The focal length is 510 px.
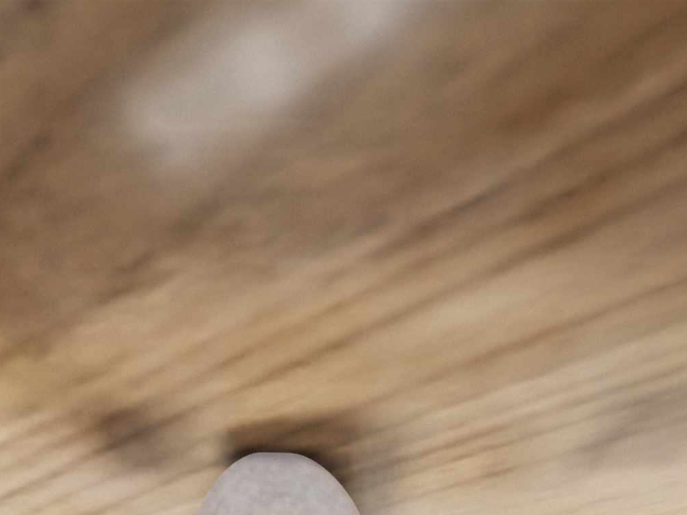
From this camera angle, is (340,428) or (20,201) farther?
(340,428)

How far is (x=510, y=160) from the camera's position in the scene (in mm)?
47

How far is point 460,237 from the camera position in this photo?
0.172ft

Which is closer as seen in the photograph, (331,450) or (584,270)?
(584,270)

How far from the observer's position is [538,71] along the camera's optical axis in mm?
41

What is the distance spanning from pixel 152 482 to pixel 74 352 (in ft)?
0.121

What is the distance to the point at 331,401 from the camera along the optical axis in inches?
2.87

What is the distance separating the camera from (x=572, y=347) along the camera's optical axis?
0.065 m

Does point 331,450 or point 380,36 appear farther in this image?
point 331,450

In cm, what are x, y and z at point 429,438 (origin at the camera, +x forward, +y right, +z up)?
(8.0, 1.4, -2.8)

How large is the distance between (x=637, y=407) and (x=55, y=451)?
0.090 meters

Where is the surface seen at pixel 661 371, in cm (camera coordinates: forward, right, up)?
(6.8, 4.3, -1.5)

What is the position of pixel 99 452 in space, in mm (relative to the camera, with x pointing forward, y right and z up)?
(83, -40, -32)

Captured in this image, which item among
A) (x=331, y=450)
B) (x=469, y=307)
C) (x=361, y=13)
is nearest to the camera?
(x=361, y=13)

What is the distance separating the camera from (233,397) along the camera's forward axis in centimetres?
7.2

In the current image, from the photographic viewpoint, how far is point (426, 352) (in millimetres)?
65

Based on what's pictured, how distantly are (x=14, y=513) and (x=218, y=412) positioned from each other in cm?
5.8

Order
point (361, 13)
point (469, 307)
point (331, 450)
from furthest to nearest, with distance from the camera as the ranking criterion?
point (331, 450), point (469, 307), point (361, 13)

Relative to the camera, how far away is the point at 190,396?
7.2 centimetres

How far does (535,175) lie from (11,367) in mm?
69

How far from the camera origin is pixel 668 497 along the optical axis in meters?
0.094

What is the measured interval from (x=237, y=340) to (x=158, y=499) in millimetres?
51

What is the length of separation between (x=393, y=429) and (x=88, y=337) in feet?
0.148
